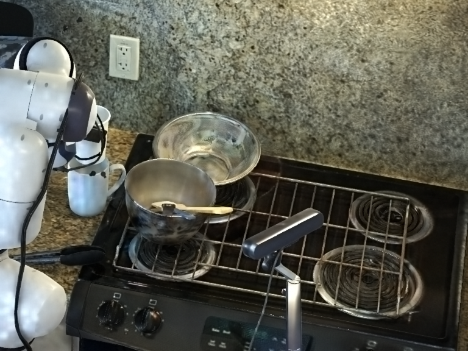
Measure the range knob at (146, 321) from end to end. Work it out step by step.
True size ≈ 5.5 cm
Endpoints: (138, 330), (157, 311)
Size in pixels = √((157 − 138)² + (330 − 311)²) = 27 px
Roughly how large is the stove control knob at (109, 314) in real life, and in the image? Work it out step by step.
True size ≈ 5.4 cm
Endpoints: (102, 322), (120, 304)
Size in pixels = √((120 − 102)² + (322 − 304)²) = 25 px
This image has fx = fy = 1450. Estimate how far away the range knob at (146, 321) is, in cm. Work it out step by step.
Depth = focal length × true size / size in pixels = 1450 × 5.5 / 27 = 295.4 cm
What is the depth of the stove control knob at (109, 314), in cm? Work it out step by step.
Depth = focal length × true size / size in pixels = 1450 × 5.4 / 25 = 313.2 cm
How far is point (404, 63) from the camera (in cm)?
325.7
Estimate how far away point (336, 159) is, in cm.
345.0
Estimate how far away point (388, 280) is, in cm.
317.9
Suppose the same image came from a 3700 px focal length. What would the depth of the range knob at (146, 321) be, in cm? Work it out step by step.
Depth = focal length × true size / size in pixels = 3700 × 5.5 / 27 = 753.7 cm
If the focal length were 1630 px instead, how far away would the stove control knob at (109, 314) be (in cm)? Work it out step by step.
Depth = focal length × true size / size in pixels = 1630 × 5.4 / 25 = 352.1 cm
